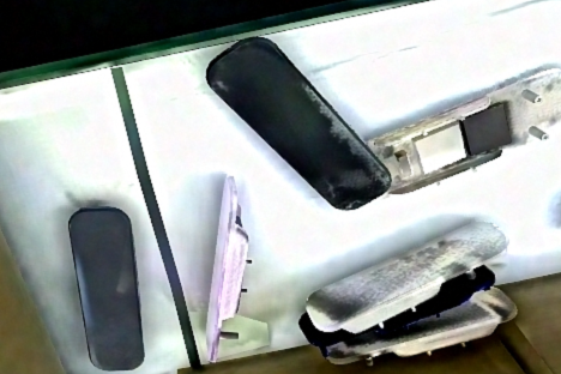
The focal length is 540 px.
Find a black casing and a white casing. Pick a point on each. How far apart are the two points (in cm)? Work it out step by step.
Black casing: at (348, 172), depth ≈ 25.2 cm
White casing: at (390, 290), depth ≈ 26.9 cm
Gap in the image plane ≈ 6.3 cm
Depth gap = 26.9 - 25.2 = 1.7 cm
Total distance = √(gap in the image plane² + depth gap²) = √(6.3² + 1.7²) = 6.5 cm
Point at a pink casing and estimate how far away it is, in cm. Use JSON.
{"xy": [231, 253], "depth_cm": 25.1}
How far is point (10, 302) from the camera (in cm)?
26.7
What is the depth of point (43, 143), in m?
0.256
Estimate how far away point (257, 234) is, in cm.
28.1
